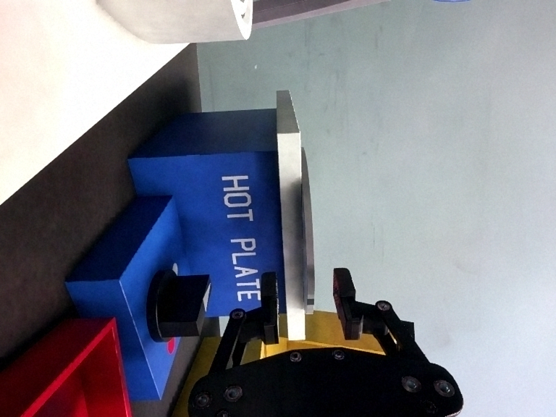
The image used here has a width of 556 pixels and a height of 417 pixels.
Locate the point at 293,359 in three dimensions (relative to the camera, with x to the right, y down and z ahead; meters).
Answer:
(0.006, 0.055, 0.122)

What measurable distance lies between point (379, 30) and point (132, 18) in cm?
67.6

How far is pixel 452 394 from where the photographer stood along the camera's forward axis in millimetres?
108

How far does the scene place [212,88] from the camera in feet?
2.157

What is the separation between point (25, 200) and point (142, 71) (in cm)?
7.0

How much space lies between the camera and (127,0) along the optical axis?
0.061 metres

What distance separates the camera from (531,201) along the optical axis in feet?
2.204

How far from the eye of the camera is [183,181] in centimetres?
19.5

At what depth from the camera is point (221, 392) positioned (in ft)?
0.369

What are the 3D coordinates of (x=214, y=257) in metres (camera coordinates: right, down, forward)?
(-0.042, 0.032, 0.221)

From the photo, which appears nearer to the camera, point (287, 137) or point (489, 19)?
point (287, 137)

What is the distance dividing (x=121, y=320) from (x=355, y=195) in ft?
1.936

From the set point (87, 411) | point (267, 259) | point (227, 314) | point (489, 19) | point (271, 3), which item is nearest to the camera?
point (87, 411)

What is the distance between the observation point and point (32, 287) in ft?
0.377

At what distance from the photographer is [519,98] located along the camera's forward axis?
0.642m

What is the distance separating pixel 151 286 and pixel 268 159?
90mm

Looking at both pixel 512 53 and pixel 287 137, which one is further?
pixel 512 53
